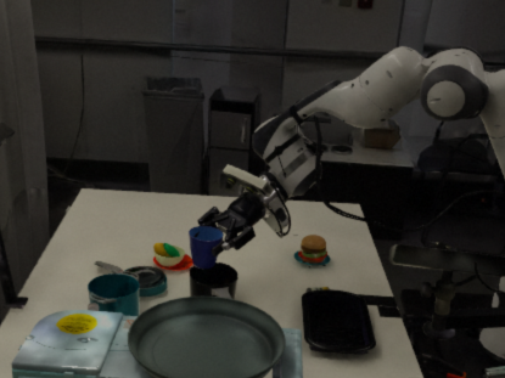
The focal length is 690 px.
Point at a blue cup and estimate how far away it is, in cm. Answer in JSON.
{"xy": [202, 259], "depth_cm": 156.2}
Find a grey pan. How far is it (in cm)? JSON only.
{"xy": [184, 337], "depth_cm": 114.5}
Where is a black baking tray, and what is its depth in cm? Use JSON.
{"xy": [324, 332], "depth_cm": 156.1}
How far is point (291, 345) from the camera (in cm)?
114.9
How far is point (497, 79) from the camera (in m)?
1.303
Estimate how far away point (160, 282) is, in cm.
167.0
